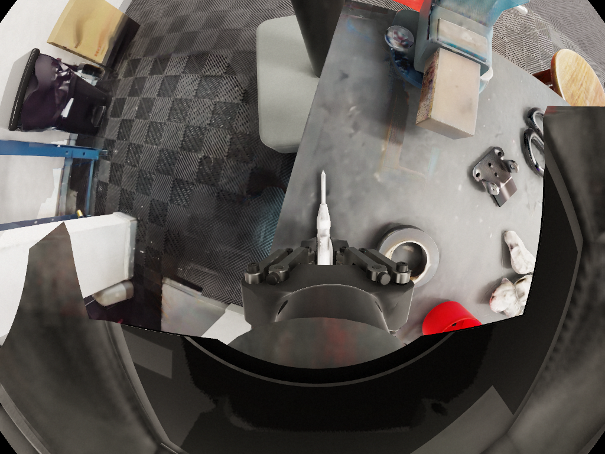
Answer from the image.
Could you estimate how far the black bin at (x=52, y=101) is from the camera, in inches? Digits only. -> 30.4
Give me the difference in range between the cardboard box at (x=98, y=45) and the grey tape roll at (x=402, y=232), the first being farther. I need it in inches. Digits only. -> 29.1
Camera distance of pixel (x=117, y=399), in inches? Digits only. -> 0.5
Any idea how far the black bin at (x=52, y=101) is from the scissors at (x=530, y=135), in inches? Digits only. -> 72.4
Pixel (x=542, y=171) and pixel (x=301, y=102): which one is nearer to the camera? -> pixel (x=542, y=171)
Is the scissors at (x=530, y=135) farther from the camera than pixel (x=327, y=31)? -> no
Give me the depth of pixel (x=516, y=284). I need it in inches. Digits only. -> 8.0
